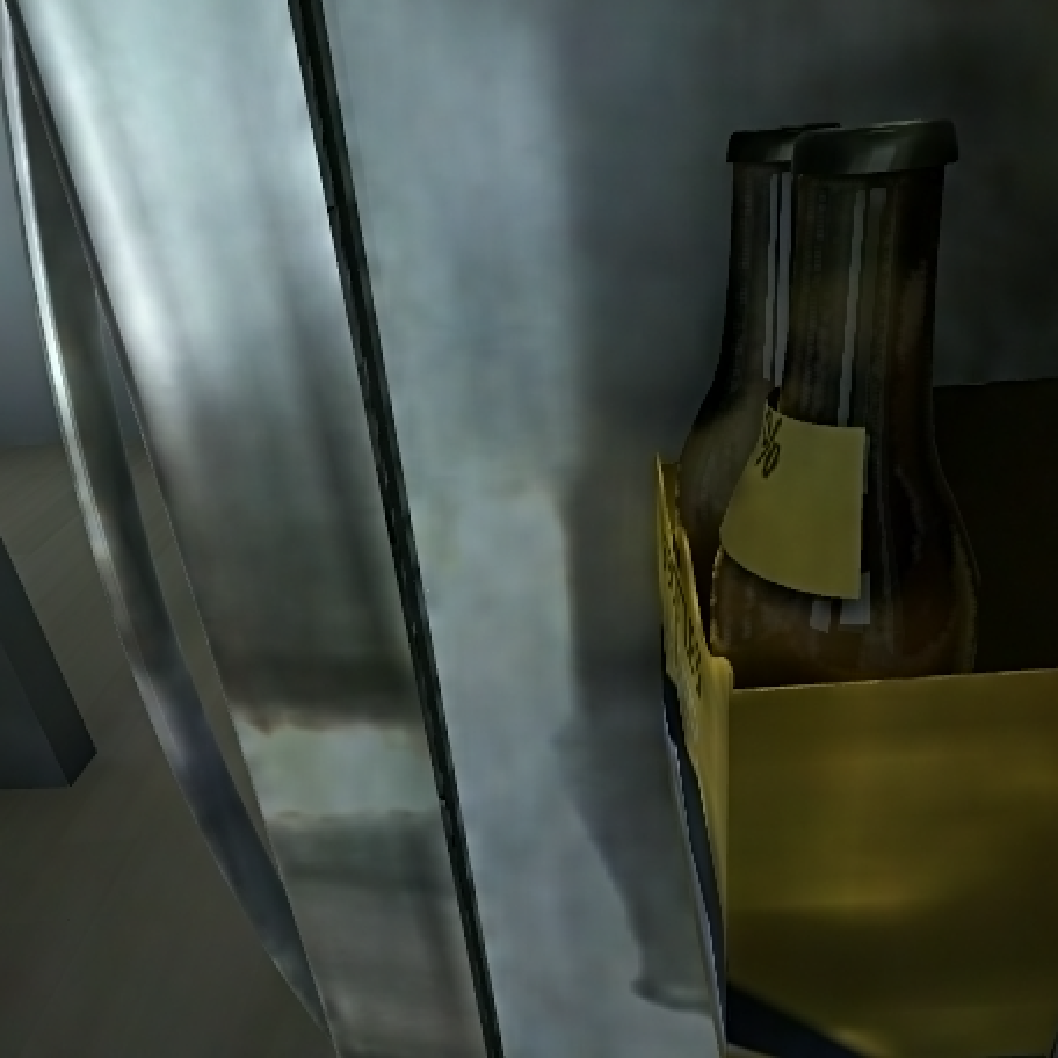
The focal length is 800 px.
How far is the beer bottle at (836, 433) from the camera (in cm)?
15.2
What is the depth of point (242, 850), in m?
0.46
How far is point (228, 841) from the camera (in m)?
0.45
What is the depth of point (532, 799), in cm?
34.6
